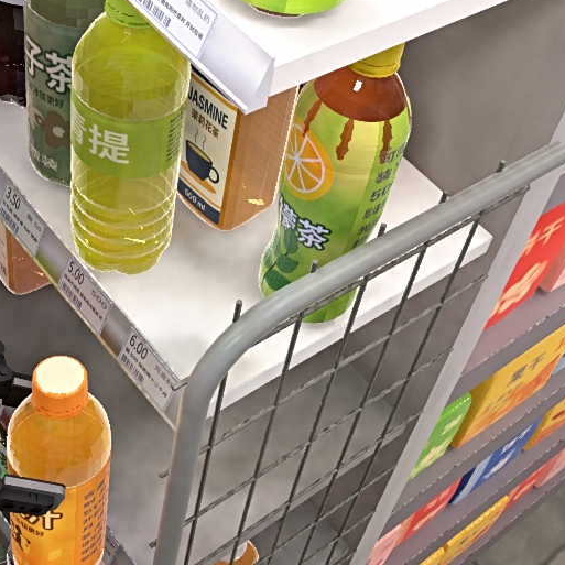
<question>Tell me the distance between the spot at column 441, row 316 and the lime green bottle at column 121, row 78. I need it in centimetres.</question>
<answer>38.0 centimetres</answer>
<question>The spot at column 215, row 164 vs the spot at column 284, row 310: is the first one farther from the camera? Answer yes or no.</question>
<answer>Yes</answer>
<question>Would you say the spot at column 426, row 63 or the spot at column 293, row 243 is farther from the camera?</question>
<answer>The spot at column 426, row 63</answer>
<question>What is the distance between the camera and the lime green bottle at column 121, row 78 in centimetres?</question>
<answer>53.8 centimetres</answer>
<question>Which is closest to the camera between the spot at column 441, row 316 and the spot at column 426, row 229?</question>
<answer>The spot at column 426, row 229</answer>
